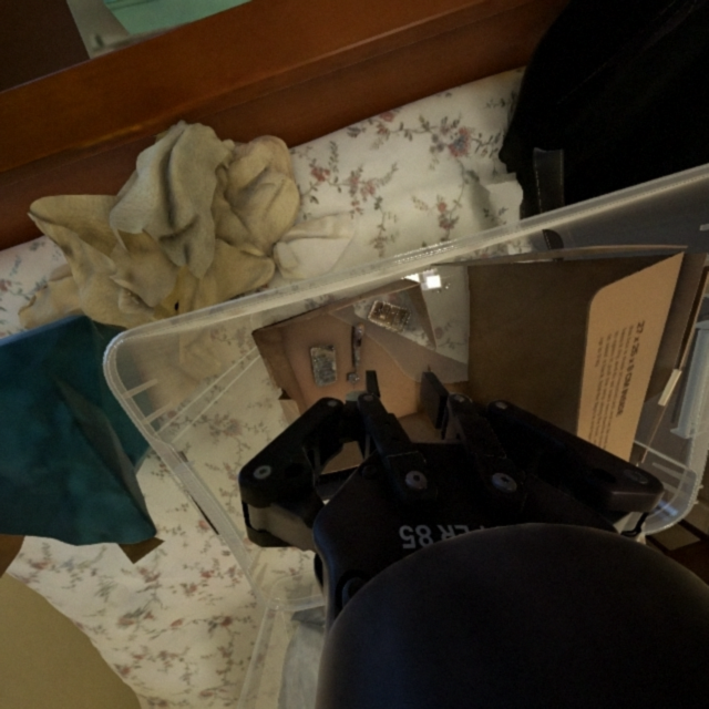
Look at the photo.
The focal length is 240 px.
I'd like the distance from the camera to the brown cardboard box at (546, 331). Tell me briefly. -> Roughly 34cm from the viewpoint.
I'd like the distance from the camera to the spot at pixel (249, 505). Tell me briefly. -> Roughly 8cm from the viewpoint.
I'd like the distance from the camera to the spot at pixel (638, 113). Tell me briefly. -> Roughly 24cm from the viewpoint.
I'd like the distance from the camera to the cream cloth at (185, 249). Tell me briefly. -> Roughly 28cm from the viewpoint.
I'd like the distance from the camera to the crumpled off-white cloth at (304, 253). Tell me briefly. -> Roughly 40cm from the viewpoint.
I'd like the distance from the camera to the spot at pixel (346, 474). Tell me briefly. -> Roughly 45cm from the viewpoint.
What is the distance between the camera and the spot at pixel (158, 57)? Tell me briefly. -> Looks like 24cm.
